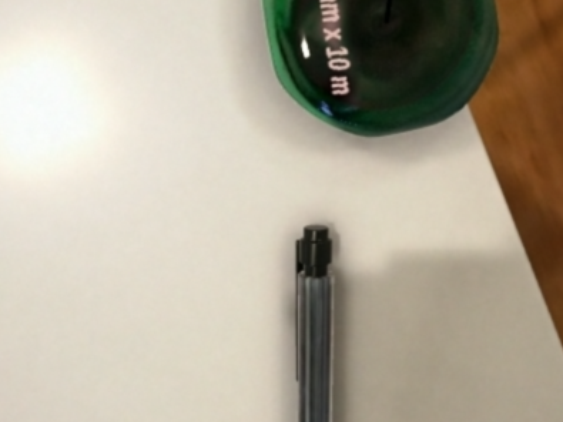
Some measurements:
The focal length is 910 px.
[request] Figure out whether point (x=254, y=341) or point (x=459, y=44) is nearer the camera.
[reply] point (x=459, y=44)
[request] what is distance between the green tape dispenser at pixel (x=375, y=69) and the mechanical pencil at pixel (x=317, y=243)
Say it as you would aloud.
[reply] forty-five millimetres
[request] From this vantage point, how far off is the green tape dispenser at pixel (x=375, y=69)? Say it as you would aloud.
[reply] two hundred four millimetres
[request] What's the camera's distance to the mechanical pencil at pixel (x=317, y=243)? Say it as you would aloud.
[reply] two hundred twenty-two millimetres
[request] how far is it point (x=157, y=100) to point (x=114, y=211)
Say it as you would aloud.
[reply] thirty millimetres
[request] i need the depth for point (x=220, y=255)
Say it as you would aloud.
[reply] two hundred thirty-two millimetres
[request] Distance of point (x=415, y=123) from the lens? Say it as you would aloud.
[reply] two hundred eight millimetres
